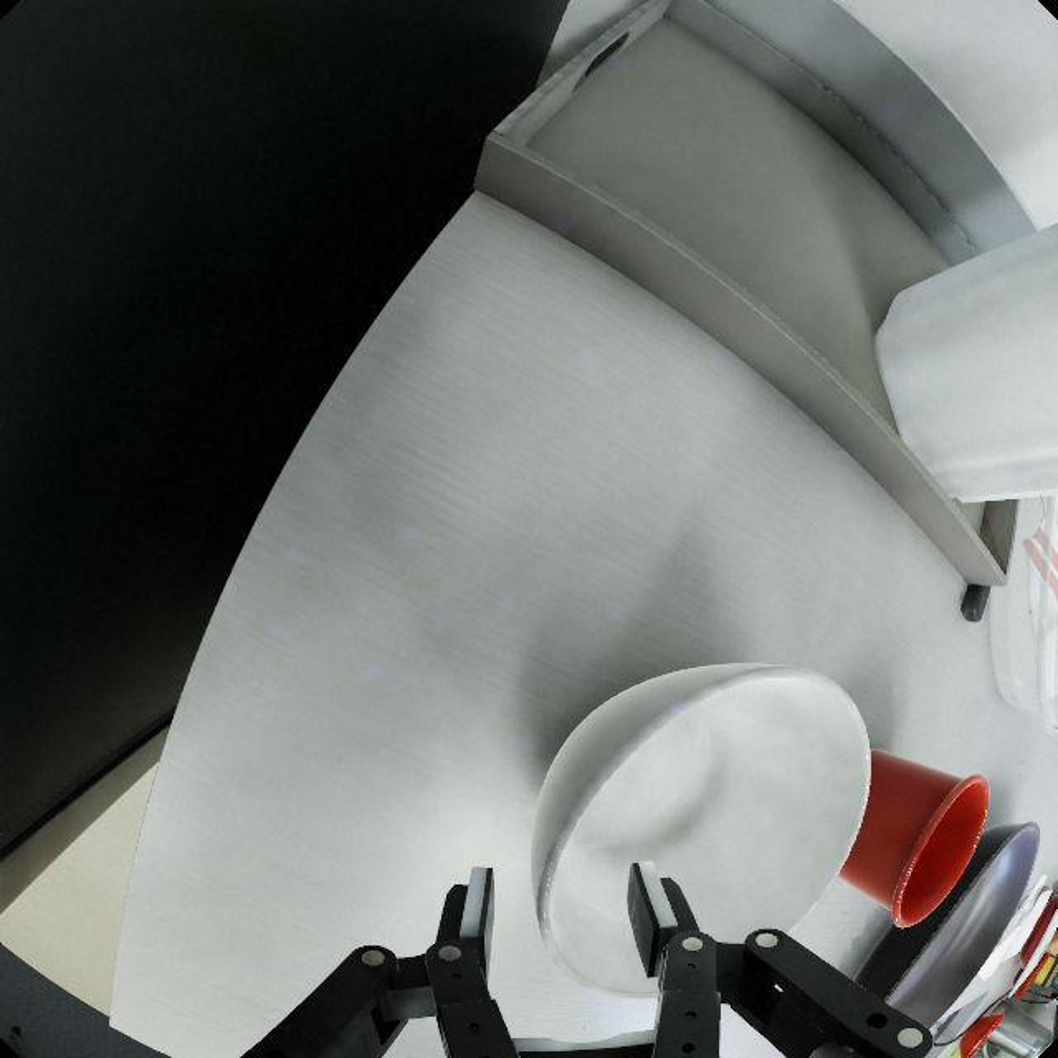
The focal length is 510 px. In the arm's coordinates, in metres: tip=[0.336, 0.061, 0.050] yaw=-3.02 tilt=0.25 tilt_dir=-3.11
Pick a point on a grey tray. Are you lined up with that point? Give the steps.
Grey tray: at (622, 141)
Going straight down, the gripper lands at: (549, 858)
Offset right in the image ≈ 0.052 m
Offset up in the image ≈ 0.320 m
Image right, in the arm's axes = (cos(yaw), sin(yaw)) = (cos(-3.02), sin(-3.02)) = (-0.993, -0.121)
Image up, in the arm's axes = (-sin(yaw), cos(yaw)) = (0.121, -0.993)
Move = offset right × image right + offset up × image up = 0.052 × (-0.993, -0.121) + 0.320 × (0.121, -0.993) = (-0.013, -0.324) m
Target = tip + move = (0.336, 0.061) + (-0.013, -0.324) = (0.323, -0.263) m
Distance to move = √((-0.013)² + (-0.324)²) = 0.324 m
Lined up (within 0.02 m)? 0.324 ≥ 0.02, so no
